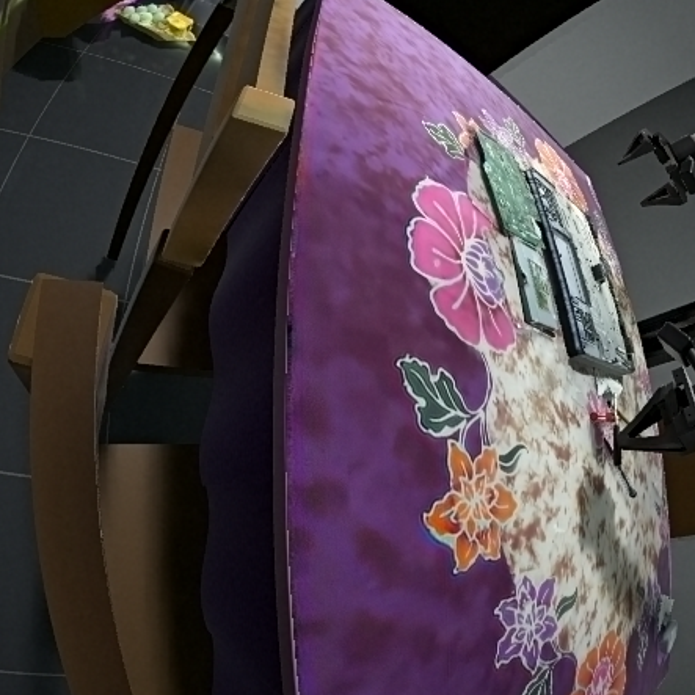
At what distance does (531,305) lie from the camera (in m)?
0.439

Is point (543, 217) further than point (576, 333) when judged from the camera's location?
Yes

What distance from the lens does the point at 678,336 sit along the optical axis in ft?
1.211

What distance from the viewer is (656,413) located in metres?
0.380

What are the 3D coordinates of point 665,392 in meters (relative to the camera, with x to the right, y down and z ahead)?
(0.324, 0.043, 0.353)

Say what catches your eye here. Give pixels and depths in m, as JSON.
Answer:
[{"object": "open laptop chassis", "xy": [574, 298], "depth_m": 0.502}, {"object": "green circuit board", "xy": [510, 201], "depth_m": 0.493}]

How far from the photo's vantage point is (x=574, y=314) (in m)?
0.475

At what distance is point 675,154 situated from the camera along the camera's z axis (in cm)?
50.4

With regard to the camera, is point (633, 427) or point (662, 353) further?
point (662, 353)

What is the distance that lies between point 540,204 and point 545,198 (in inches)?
1.10

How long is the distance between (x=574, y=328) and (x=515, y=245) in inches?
4.98

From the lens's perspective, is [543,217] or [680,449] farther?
[543,217]

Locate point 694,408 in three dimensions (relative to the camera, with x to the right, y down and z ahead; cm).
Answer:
(31.6, 5.3, 30.0)

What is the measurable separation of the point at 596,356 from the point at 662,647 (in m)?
0.550

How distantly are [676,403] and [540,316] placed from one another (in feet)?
0.590

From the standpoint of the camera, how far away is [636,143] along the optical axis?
562mm

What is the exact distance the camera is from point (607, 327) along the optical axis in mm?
545

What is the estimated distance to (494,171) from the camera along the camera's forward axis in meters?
0.496
